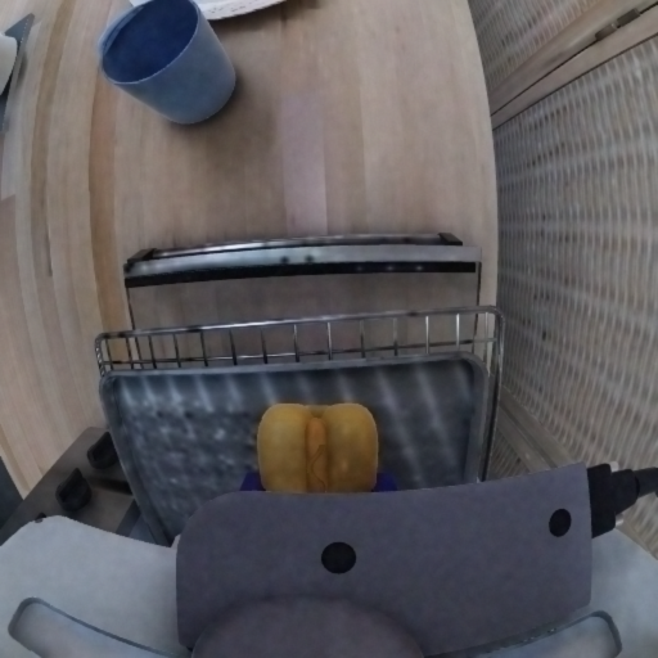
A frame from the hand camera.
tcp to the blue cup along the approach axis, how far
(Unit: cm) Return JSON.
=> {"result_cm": 6}
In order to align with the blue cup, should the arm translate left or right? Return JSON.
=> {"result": "left"}
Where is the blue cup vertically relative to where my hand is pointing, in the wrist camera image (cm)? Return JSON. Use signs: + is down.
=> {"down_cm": -30}
